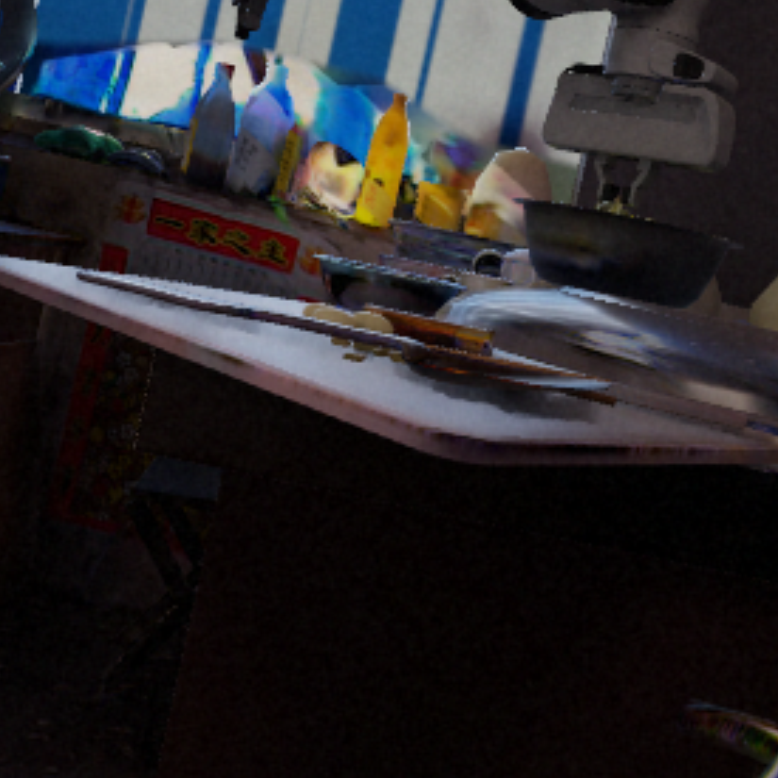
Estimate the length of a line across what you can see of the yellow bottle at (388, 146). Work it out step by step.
True span ≈ 24.1 cm
Edge pixels: (370, 225), (401, 93)
Span in pixels = √((401 - 370)² + (225 - 93)²) = 136 px
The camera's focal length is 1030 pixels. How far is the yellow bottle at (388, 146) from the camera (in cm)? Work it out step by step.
Depth = focal length · true span / span in pixels = 1030 · 24.1 / 136 = 182.5 cm
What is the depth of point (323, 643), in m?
0.60
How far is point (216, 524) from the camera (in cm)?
59.4
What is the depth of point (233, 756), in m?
0.60
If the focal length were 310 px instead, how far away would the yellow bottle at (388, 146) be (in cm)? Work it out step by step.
Depth = focal length · true span / span in pixels = 310 · 24.1 / 136 = 54.9 cm
